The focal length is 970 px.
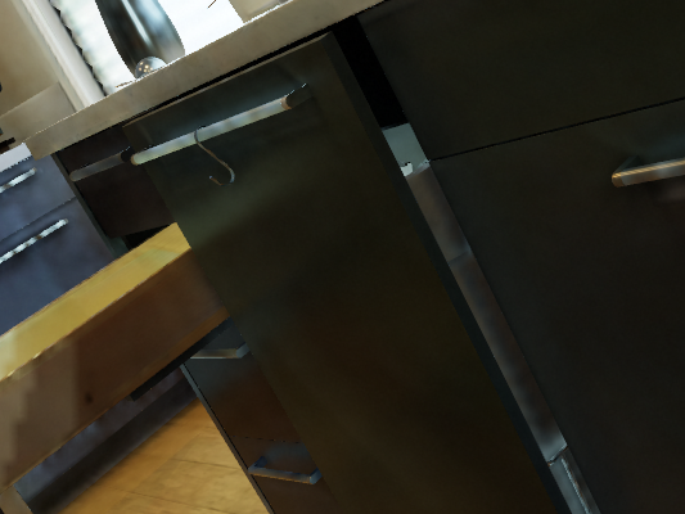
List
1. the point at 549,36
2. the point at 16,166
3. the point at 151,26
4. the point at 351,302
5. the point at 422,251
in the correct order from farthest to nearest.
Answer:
the point at 16,166 > the point at 151,26 > the point at 351,302 > the point at 422,251 > the point at 549,36

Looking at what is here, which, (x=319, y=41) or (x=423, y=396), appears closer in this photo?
(x=319, y=41)

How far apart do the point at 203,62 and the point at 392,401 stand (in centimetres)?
43.6

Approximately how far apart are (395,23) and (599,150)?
0.218 m

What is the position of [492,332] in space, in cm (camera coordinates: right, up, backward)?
(16.4, -8.2, -105.3)

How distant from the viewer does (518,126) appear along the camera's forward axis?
834mm

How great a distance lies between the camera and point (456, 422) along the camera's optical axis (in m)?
1.044

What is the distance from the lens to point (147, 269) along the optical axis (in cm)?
151.1

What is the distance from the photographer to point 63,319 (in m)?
1.423

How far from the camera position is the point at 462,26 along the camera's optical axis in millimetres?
817

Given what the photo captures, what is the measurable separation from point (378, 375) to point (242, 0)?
2.145ft

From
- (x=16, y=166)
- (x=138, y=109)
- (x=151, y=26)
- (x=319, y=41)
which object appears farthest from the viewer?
(x=16, y=166)

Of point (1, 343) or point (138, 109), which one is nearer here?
point (138, 109)

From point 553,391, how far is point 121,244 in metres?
0.797

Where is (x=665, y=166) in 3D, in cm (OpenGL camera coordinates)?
(24.1, 6.8, -71.7)

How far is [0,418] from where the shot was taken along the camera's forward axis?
3.628ft

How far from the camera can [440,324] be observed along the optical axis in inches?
38.26

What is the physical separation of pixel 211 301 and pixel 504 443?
0.463 m

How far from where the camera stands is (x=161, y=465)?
261.2 cm

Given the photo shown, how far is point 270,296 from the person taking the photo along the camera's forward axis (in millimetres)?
1170

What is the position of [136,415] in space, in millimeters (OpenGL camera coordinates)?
(-601, -464, -2847)

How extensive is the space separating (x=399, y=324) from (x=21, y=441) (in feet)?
1.507

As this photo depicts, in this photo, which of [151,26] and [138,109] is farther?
[151,26]
